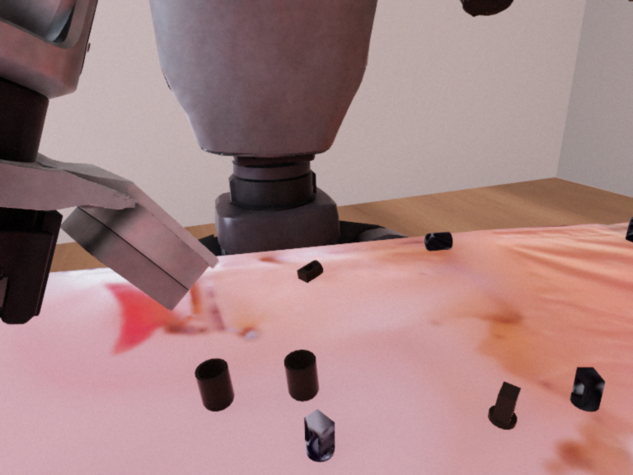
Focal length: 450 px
Prompt: In this picture, how far from the camera is the dark hollow cylinder @ (300,359)? (Unit: meters) Reply in plain English.
Response: Its depth is about 0.214 metres.

Prompt: how about the surface at (83,214), is it farther than 0.07 metres from the camera
Return a boolean.
Response: true

Prompt: What's the z-distance of the black hollow cylinder @ (213,380) from the camera? (Unit: meters) Reply in plain English.
Response: The depth is 0.195 metres.

Prompt: Which of the small black block @ (589,378) and the surface at (171,249) is at the front, depth-wise? Reply in plain English.
Response: Looks like the surface at (171,249).

Prompt: distance camera the surface at (279,228)
(Unit: meters) Reply in plain English.
Response: It's about 0.462 metres away.

Prompt: Has the surface at (243,191) got more than 0.6 metres of space between it and the camera? Return a boolean.
Response: false

Prompt: What is the depth value of the surface at (63,93)? (Unit: meters) Reply in plain English.
Response: 0.138 metres, roughly.

Prompt: How far is the surface at (305,170) from where the picture was taken? (Unit: meters) Reply in plain English.
Response: Its depth is about 0.477 metres.

